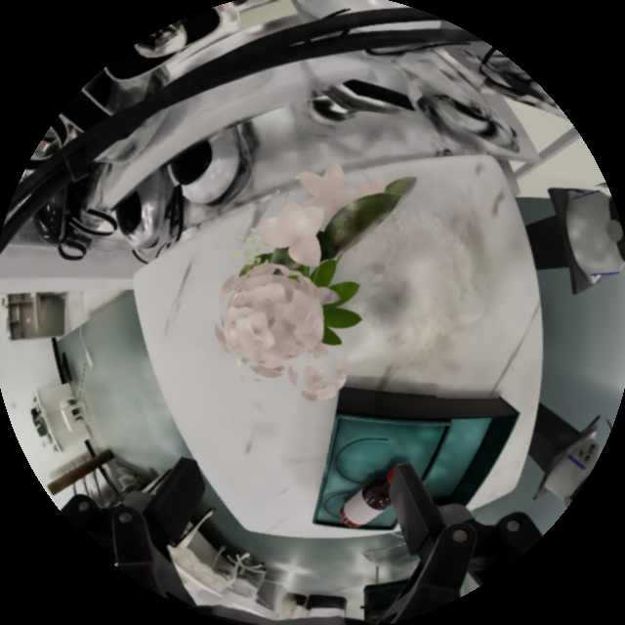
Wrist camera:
Please tell me whether the surface at (335,222) or the small bottle near (380,501) is farther from the camera. the small bottle near (380,501)
What's the camera depth reading for the surface at (257,189)? A rough figure will do. 74 cm
If I'm looking through this camera, how far away is the pink artificial flowers near (262,314)? A rough figure will do. 11 cm
Depth to the surface at (177,108), please. A rough figure will do. 35 cm
Could you figure out which of the surface at (254,281) and the surface at (397,500) is farther away? the surface at (254,281)
Camera-to-surface at (298,299) range? A rough figure will do. 11 cm
Find the distance between the surface at (167,144) and the camera. A rough figure will do. 36 cm
